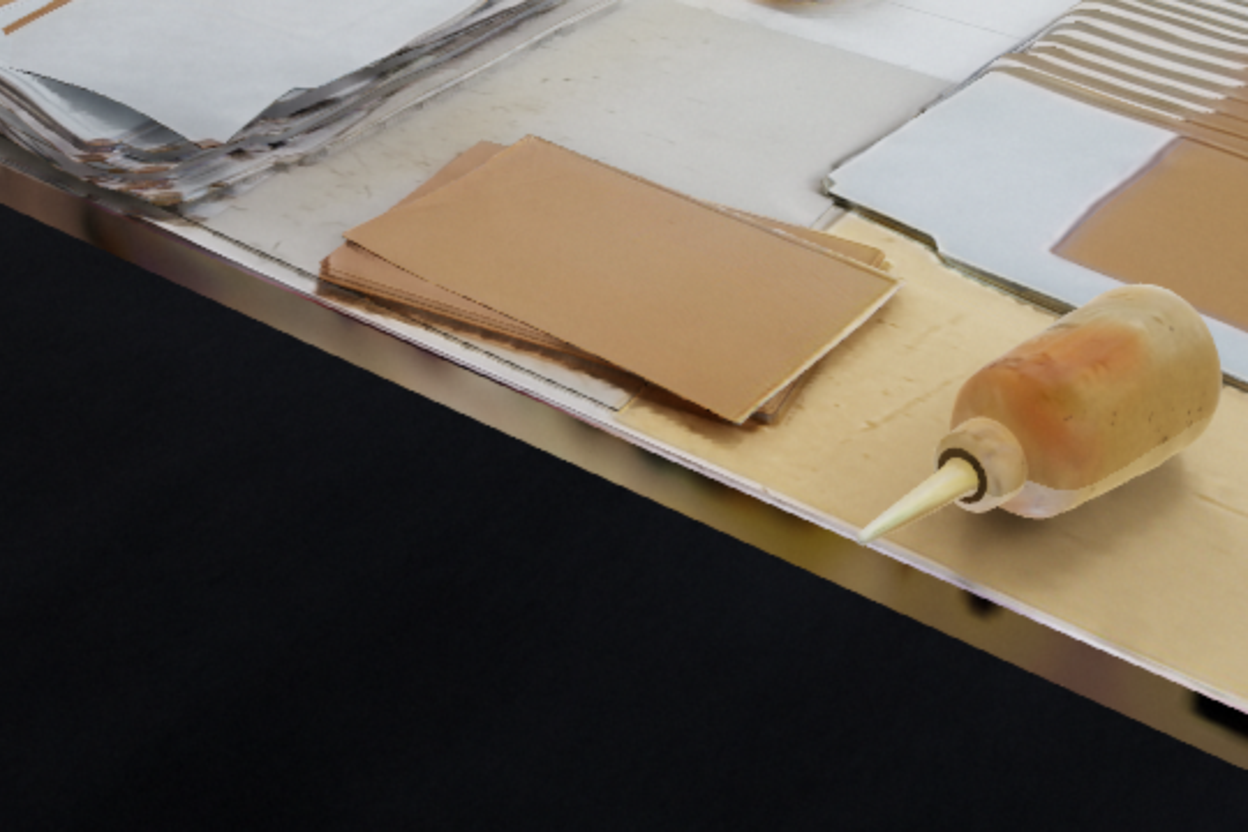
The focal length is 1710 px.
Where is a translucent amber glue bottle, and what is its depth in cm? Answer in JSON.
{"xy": [1128, 398], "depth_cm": 59.9}
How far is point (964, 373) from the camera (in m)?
0.698
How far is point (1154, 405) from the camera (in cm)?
60.7
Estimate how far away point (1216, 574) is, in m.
0.602
